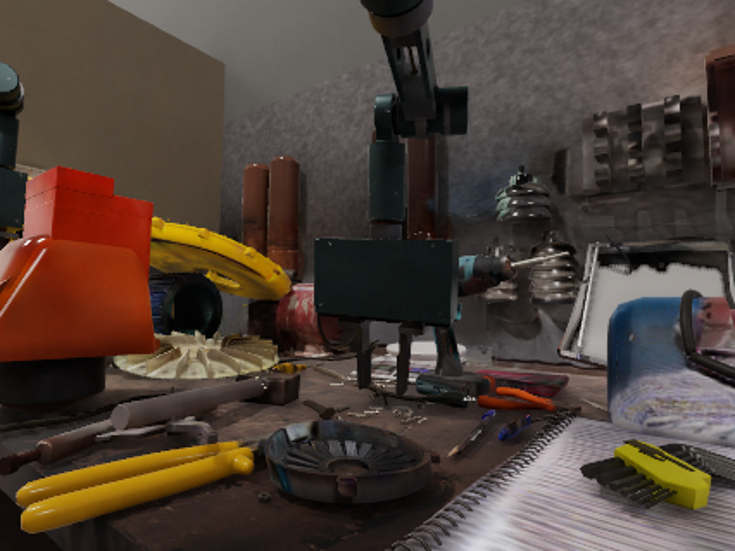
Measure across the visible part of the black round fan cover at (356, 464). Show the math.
Actual size ≈ 10.1 cm
Endpoints: (267, 464), (430, 464)
Apparent size = 430 − 267 = 163 px
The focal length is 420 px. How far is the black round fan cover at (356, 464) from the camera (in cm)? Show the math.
Depth = focal length × actual size / apparent size = 420 × 10.1 / 163 = 26.0 cm
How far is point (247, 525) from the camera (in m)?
0.224
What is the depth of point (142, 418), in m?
0.323
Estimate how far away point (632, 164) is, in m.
0.639
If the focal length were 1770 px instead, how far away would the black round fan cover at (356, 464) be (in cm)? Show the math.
Depth = focal length × actual size / apparent size = 1770 × 10.1 / 163 = 109.7 cm
